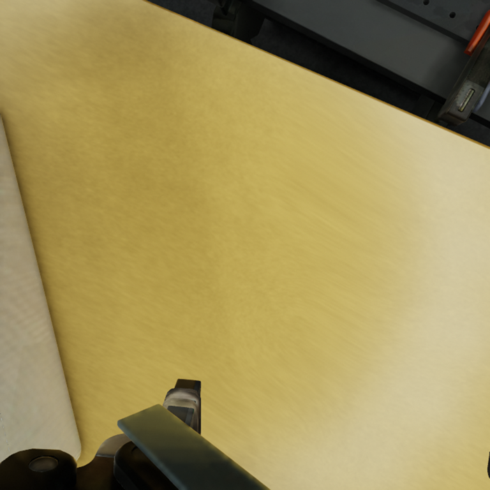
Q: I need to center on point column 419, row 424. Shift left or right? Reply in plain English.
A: I'm going with right.
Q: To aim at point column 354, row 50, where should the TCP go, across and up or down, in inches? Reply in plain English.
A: Correction is 2.5 inches right and 7.1 inches up.
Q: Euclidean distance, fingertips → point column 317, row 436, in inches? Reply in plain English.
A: Close to 12.6 inches.
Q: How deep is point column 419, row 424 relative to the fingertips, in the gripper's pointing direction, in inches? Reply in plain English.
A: About 10.7 inches along the axis.
